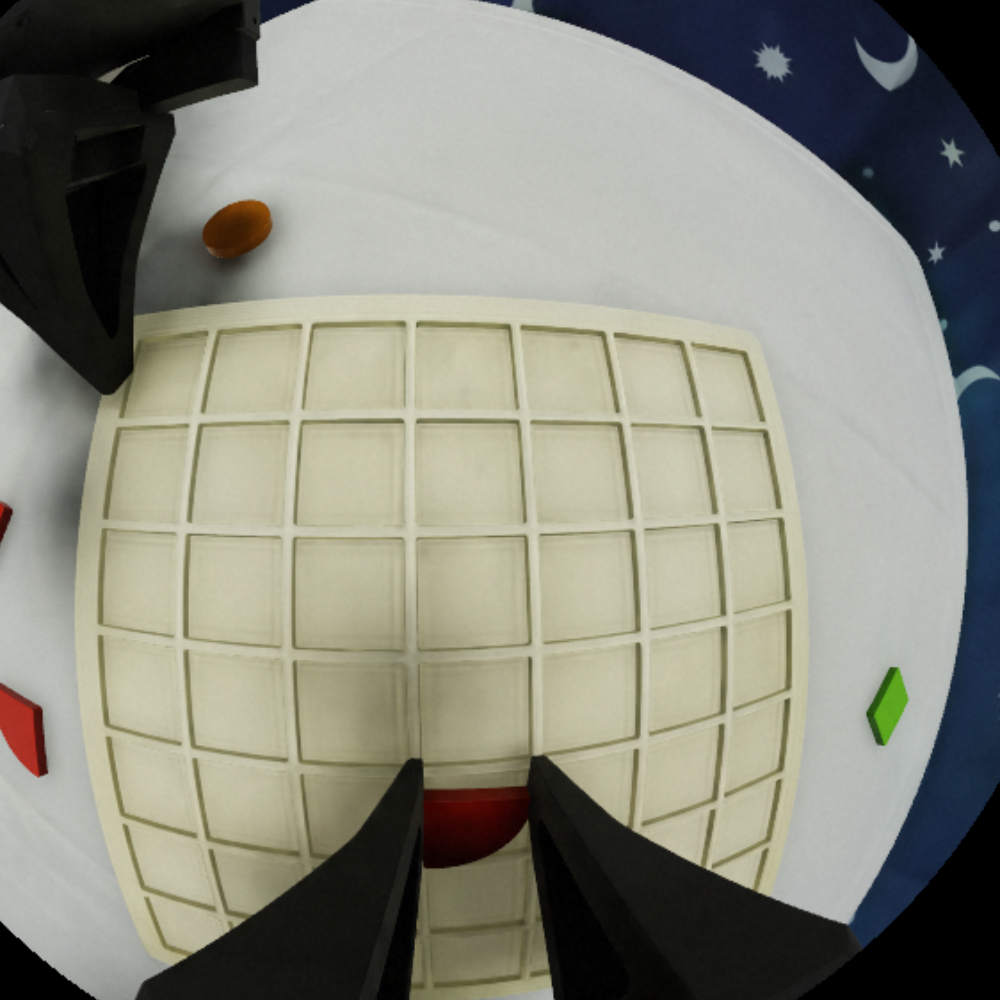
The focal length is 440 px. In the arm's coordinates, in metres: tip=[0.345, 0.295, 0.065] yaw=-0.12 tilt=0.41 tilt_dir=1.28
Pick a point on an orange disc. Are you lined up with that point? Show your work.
Orange disc: at (219, 239)
Where the gripper would land: (473, 766)
Gap right in the image ~ -0.084 m
Gap up in the image ~ 0.152 m
Image right, in the arm's axes = (cos(yaw), sin(yaw)) = (cos(-0.12), sin(-0.12)) = (0.993, -0.120)
Image up, in the arm's axes = (-sin(yaw), cos(yaw)) = (0.120, 0.993)
Move = gap right * image right + gap up * image up = -0.084 * (0.993, -0.120) + 0.152 * (0.120, 0.993) = (-0.065, 0.161) m
Goal = tip + move = (0.345, 0.295) + (-0.065, 0.161) = (0.280, 0.456) m
Length of the move = sqrt((-0.065)**2 + 0.161**2) = 0.174 m
Lined up (within 0.02 m)? 0.174 >= 0.02, so no
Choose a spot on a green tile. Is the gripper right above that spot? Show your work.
Green tile: at (879, 709)
Where the gripper would land: (473, 766)
Gap right in the image ~ 0.168 m
Gap up in the image ~ -0.022 m (measured in the arm's xy plane; from this camera angle, the point appears above the landing spot)
Image right, in the arm's axes = (cos(yaw), sin(yaw)) = (cos(-0.12), sin(-0.12)) = (0.993, -0.120)
Image up, in the arm's axes = (-sin(yaw), cos(yaw)) = (0.120, 0.993)
Move = gap right * image right + gap up * image up = 0.168 * (0.993, -0.120) + (-0.022) * (0.120, 0.993) = (0.164, -0.042) m
Goal = tip + move = (0.345, 0.295) + (0.164, -0.042) = (0.509, 0.253) m
Length of the move = sqrt(0.164**2 + (-0.042)**2) = 0.169 m
Lined up (within 0.02 m)? 0.169 >= 0.02, so no
